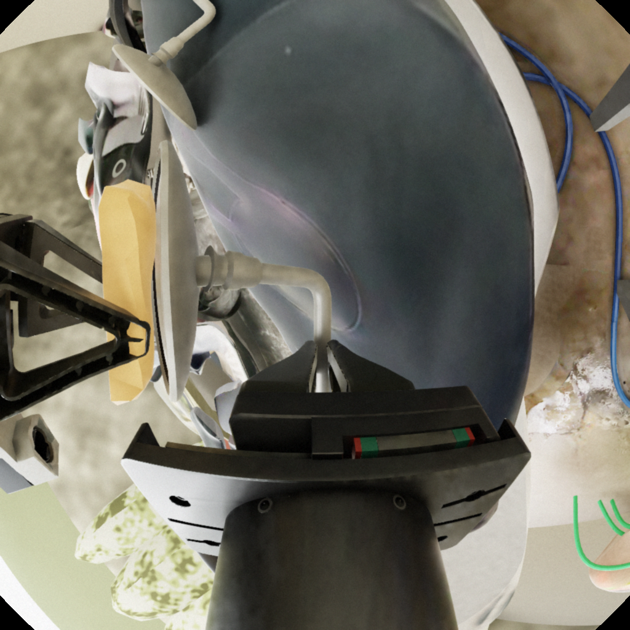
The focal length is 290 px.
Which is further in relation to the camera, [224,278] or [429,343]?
[429,343]

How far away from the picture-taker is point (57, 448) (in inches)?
4.39

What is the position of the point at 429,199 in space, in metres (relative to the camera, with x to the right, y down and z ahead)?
(0.074, -0.075, 0.169)

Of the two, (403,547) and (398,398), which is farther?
(398,398)

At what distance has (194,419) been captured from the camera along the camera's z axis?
5.647 ft

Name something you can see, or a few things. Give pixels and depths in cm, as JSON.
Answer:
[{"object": "green hose", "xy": [575, 496], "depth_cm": 72.7}, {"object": "round side mirror", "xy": [170, 95], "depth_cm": 14.6}, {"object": "orange sponge", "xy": [129, 253], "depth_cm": 8.1}, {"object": "blue water hose", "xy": [563, 166], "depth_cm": 51.2}]

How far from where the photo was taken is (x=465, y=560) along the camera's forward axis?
337mm

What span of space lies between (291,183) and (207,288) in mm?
138

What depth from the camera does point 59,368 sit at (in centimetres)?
7.6

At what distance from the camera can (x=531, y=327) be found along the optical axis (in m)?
0.198

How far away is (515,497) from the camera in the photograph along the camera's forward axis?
401mm

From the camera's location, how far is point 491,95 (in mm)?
126

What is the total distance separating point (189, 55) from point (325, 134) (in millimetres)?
156

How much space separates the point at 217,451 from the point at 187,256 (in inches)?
2.32

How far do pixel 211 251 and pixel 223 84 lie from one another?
0.159 m

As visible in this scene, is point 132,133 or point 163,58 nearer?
point 163,58

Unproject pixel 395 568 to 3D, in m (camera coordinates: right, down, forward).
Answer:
(0.014, 0.045, 0.037)

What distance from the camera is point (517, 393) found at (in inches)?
8.33
